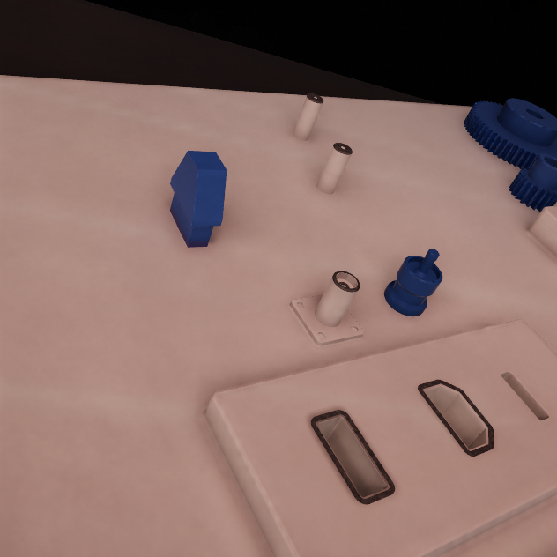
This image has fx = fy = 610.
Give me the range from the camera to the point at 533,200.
Around 29.1 cm.
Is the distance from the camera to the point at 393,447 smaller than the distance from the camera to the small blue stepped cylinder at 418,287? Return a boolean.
True
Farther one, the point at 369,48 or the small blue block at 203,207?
The point at 369,48.
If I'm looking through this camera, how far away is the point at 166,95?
Around 25.8 cm.
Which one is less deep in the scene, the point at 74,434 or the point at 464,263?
The point at 74,434.
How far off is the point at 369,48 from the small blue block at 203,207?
Around 67.9 cm.
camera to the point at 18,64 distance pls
Around 25.1 cm.
